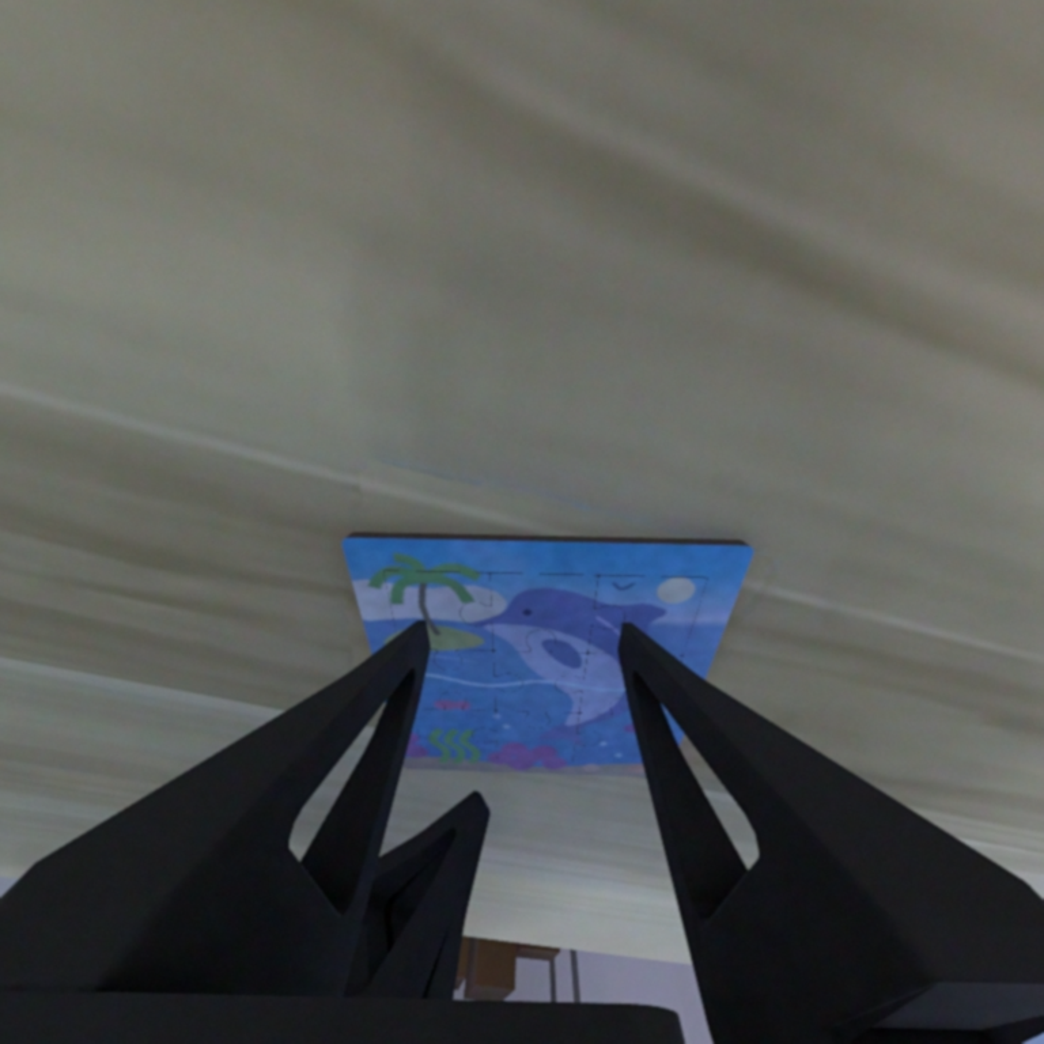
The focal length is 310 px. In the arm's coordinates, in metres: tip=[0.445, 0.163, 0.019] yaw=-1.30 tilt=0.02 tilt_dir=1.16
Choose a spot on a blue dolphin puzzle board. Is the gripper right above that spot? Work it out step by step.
Blue dolphin puzzle board: pixel (367, 560)
Spot straight below the gripper: (524, 607)
Error right in the picture ≈ -0.057 m
Error up in the picture ≈ 0.021 m
Picture right, in the arm's axes = (cos(yaw), sin(yaw)) = (cos(-1.30), sin(-1.30)) = (0.267, -0.964)
Picture up, in the arm's axes = (-sin(yaw), cos(yaw)) = (0.964, 0.267)
Move = error right × picture right + error up × picture up = -0.057 × (0.267, -0.964) + 0.021 × (0.964, 0.267) = (0.005, 0.061) m
Goal = tip + move = (0.445, 0.163) + (0.005, 0.061) = (0.450, 0.224) m
Length of the move = √(0.005² + 0.061²) = 0.061 m
Lined up (within 0.02 m)? 0.061 ≥ 0.02, so no
